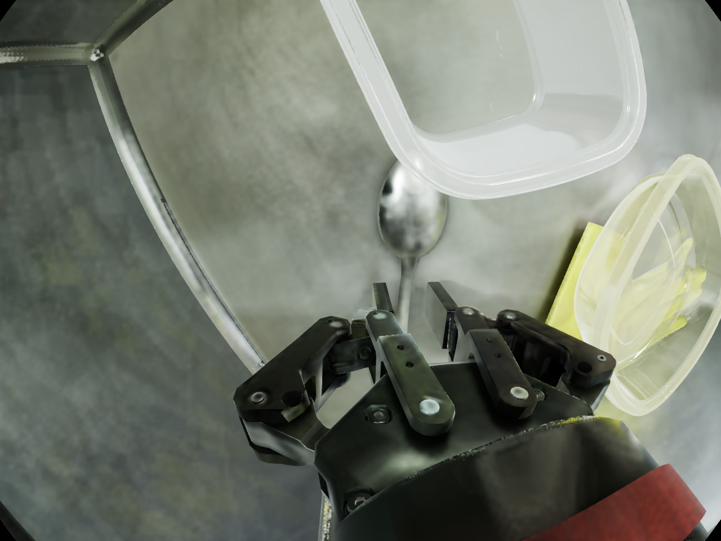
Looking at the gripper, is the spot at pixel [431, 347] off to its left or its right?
right
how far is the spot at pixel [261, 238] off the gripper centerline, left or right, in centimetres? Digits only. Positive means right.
-8.2
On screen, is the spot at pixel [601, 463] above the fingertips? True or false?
false
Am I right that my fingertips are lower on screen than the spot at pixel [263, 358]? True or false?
false
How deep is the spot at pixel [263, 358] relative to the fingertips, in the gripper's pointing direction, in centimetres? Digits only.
2.9
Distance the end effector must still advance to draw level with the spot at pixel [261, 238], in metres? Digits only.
0.014
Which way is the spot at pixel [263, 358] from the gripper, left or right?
left
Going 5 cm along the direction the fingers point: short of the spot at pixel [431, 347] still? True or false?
false
